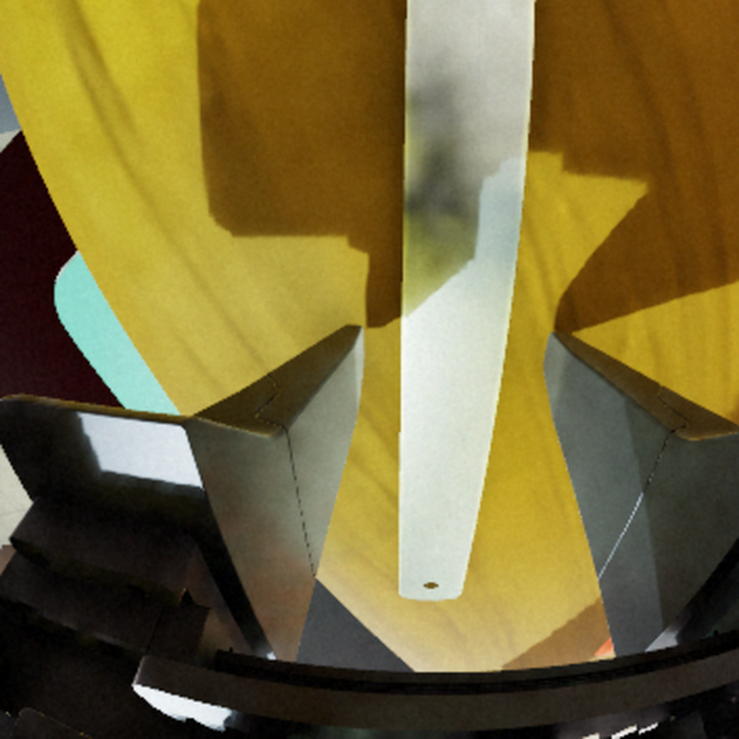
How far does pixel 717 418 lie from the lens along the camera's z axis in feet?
0.193

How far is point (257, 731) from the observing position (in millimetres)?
31

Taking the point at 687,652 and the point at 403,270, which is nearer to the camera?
the point at 687,652

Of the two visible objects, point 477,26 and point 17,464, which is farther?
point 477,26

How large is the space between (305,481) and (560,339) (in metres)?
0.063

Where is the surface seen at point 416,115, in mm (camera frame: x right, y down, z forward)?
(9, -52, 86)

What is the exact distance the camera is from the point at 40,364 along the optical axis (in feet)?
3.653

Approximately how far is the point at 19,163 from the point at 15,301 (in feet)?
1.253

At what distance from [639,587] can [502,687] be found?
1.46 inches

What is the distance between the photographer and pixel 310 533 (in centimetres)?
7.6

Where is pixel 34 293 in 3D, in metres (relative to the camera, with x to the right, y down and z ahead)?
(-0.873, -0.176, 0.987)

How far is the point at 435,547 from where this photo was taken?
162 mm

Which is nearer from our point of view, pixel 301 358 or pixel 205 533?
pixel 205 533

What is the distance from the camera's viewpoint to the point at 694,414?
6.1 centimetres

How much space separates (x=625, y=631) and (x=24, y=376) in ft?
5.048

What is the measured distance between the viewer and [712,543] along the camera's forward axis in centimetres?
4.6

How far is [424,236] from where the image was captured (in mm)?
101
